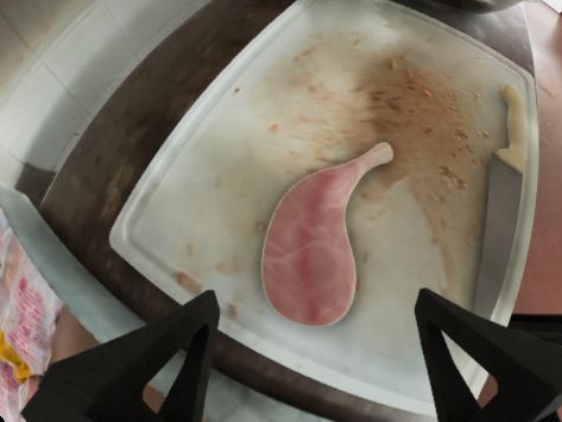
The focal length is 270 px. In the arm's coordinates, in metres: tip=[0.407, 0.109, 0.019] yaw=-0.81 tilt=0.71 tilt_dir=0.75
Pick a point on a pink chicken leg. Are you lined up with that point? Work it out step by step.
Pink chicken leg: at (291, 252)
Where the gripper would land if lowered straight down: (314, 296)
Gap right in the picture ~ -0.016 m
Gap up in the picture ~ 0.032 m
Picture right, in the arm's axes = (cos(yaw), sin(yaw)) = (cos(-0.81), sin(-0.81)) = (0.689, -0.724)
Picture up, in the arm's axes = (-sin(yaw), cos(yaw)) = (0.724, 0.689)
Move = gap right * picture right + gap up * picture up = -0.016 * (0.689, -0.724) + 0.032 * (0.724, 0.689) = (0.012, 0.034) m
Goal = tip + move = (0.407, 0.109) + (0.012, 0.034) = (0.419, 0.143) m
Distance to move = sqrt(0.012**2 + 0.034**2) = 0.036 m
Lined up (within 0.02 m)? 0.036 >= 0.02, so no
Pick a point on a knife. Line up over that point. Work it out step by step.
Knife: at (507, 159)
Where the gripper would land if lowered straight down: (314, 296)
Gap right in the picture ~ 0.214 m
Gap up in the picture ~ 0.125 m
Picture right, in the arm's axes = (cos(yaw), sin(yaw)) = (cos(-0.81), sin(-0.81)) = (0.689, -0.724)
Picture up, in the arm's axes = (-sin(yaw), cos(yaw)) = (0.724, 0.689)
Move = gap right * picture right + gap up * picture up = 0.214 * (0.689, -0.724) + 0.125 * (0.724, 0.689) = (0.238, -0.069) m
Goal = tip + move = (0.407, 0.109) + (0.238, -0.069) = (0.645, 0.040) m
Distance to move = sqrt(0.238**2 + (-0.069)**2) = 0.248 m
Lined up before the move (within 0.02 m)? 0.248 >= 0.02, so no
